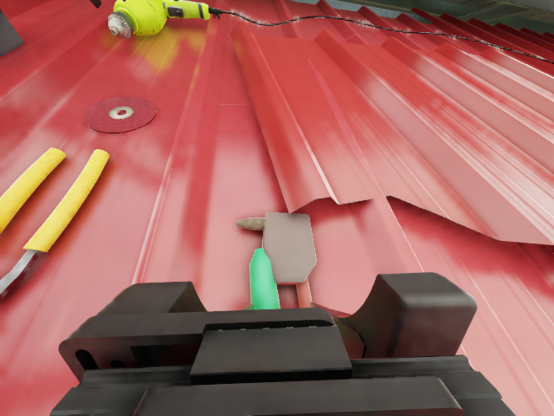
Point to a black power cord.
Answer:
(215, 11)

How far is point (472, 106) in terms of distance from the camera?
1.338 feet

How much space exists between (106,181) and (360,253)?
0.35 meters

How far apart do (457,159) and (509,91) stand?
1.875ft

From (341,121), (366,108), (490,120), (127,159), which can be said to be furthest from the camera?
(490,120)

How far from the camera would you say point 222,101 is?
1.133 ft

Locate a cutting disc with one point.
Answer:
(135, 118)

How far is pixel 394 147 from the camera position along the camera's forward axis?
0.962ft

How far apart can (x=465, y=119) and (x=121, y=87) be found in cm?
75.7

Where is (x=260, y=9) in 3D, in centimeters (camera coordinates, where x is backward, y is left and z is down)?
(-74.0, 7.2, -89.1)

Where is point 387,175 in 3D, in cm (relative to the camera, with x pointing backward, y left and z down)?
(-25.5, -17.1, -5.0)

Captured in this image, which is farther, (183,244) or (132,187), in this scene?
(132,187)

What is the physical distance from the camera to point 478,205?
23.6cm

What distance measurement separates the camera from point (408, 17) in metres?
0.97

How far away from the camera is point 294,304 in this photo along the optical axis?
176mm

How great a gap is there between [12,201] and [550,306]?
0.66 meters

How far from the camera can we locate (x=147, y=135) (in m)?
0.27

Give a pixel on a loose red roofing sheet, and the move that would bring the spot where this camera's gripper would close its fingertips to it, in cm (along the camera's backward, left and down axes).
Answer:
[498,163], offset (-16.7, -41.5, -17.2)

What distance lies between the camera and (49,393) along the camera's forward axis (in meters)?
0.12

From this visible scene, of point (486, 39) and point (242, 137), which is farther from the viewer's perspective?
point (486, 39)
